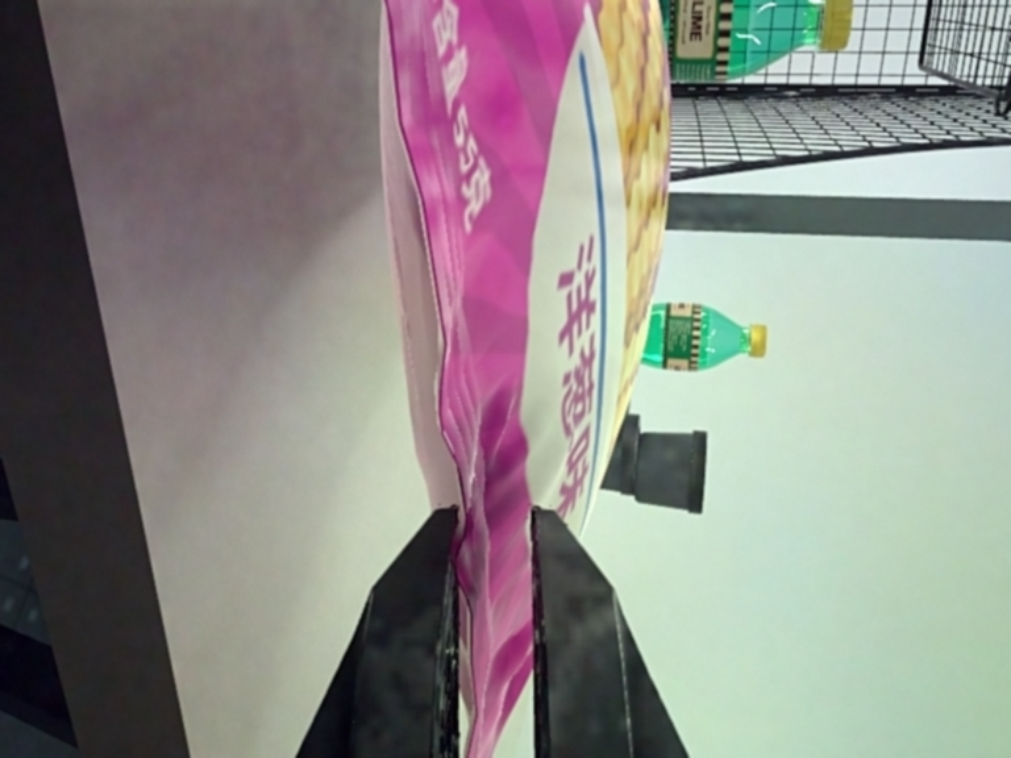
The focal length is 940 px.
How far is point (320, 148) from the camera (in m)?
0.223
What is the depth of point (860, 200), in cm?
110.3
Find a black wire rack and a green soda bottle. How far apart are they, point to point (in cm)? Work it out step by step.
Black wire rack: pixel (761, 90), depth ≈ 54.6 cm
Green soda bottle: pixel (712, 341), depth ≈ 81.4 cm
Difference in the image plane ≈ 13.9 cm
Depth difference = 81.4 − 54.6 = 26.8 cm
Total distance = √(difference in the image plane² + depth difference²) = √(13.9² + 26.8²) = 30.2 cm
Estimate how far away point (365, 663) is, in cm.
8.6
